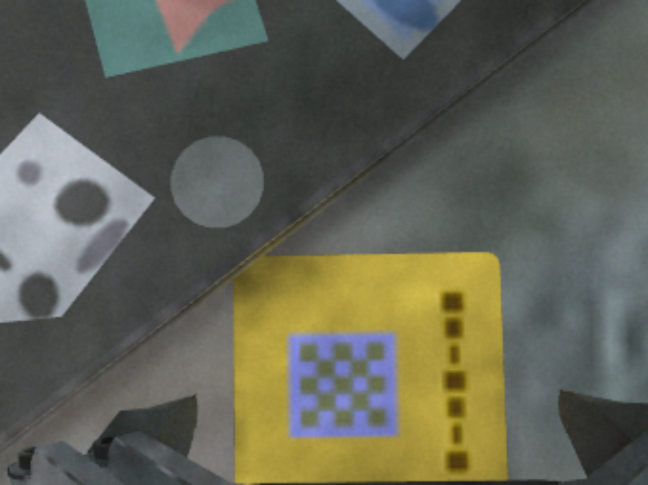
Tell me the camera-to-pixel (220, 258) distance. 0.233 m.
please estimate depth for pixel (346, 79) 0.240 m.
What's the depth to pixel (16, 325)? 0.230 m.
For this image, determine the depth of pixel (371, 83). 0.240 m.
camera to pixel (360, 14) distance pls 0.242 m.
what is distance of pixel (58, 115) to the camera 0.238 m.
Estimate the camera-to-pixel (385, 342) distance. 0.254 m.
